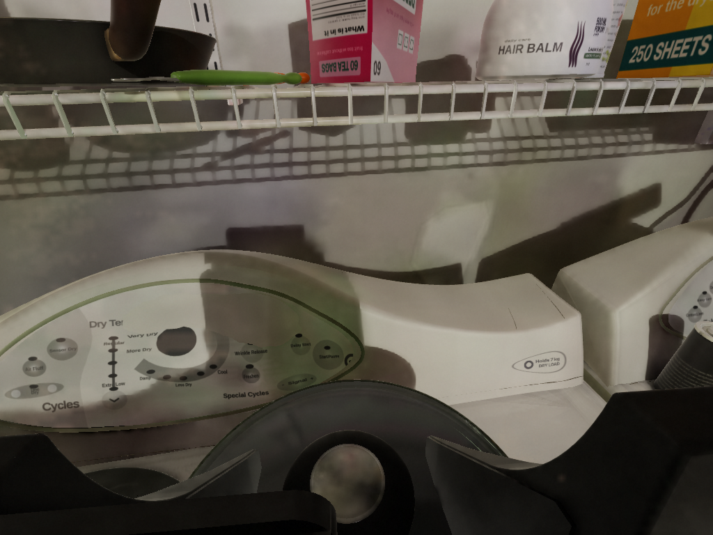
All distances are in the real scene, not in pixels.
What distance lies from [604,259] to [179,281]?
0.515m

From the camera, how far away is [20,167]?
18.43 inches

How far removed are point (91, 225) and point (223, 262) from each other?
37.0cm

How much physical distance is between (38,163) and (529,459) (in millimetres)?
729

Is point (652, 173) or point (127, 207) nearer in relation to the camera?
point (127, 207)

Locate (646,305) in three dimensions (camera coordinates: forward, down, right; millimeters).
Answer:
(372, 44, 334)

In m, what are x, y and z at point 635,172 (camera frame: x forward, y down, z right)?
(0.693, -0.204, 0.599)

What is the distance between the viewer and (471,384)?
353mm

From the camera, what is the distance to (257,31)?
45.5 cm

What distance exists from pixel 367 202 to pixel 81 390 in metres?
0.474

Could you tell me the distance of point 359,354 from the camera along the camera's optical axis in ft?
1.093

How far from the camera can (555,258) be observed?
76.3 centimetres

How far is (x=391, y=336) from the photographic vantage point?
337 millimetres

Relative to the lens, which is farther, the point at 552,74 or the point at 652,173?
the point at 652,173

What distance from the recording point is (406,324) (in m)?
0.338

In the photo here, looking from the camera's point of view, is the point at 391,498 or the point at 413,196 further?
the point at 413,196

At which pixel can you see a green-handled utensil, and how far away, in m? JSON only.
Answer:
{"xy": [224, 80], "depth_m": 0.227}

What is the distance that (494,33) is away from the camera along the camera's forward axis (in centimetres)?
28.1
